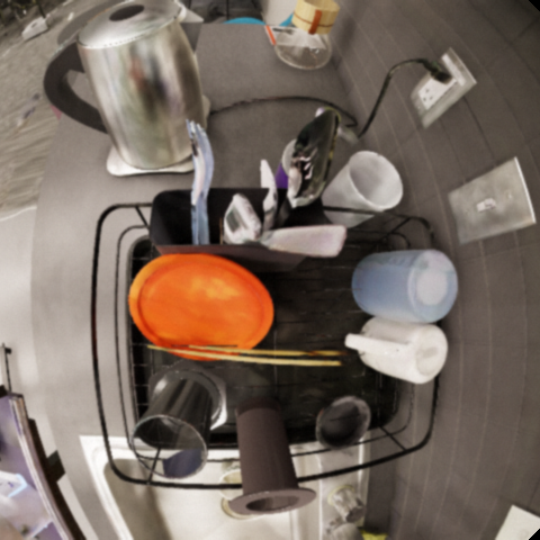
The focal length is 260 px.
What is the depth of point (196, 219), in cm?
24.1
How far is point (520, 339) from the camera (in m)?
0.17
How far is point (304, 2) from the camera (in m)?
0.29
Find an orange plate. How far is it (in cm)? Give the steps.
Location: (208, 315)
Edges: (129, 294), (273, 310)
Apparent size = sqrt((273 - 129)^2 + (310 - 294)^2) = 145 px
Real size ≈ 15.0 cm
Depth = focal length * real size / apparent size = 260 * 15.0 / 145 = 26.9 cm
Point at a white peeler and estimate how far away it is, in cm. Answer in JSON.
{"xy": [236, 218], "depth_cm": 20.3}
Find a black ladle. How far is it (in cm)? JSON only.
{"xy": [313, 136], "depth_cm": 19.0}
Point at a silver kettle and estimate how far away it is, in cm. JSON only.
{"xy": [131, 65], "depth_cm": 17.2}
